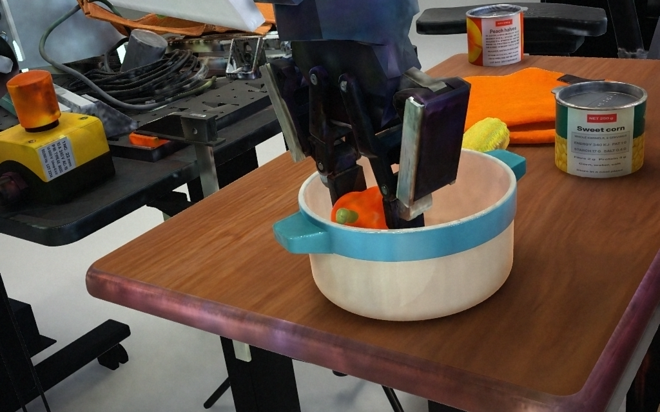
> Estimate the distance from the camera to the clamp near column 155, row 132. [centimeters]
73.1
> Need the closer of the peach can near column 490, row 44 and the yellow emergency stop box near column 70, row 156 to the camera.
yellow emergency stop box
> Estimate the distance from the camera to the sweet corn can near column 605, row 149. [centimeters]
55.4
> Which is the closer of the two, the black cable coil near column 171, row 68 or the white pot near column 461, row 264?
white pot
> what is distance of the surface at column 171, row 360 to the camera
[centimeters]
172.1
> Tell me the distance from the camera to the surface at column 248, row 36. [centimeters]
96.3
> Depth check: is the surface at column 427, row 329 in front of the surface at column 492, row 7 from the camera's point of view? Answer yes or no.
yes
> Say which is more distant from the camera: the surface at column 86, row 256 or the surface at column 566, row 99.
surface at column 86, row 256
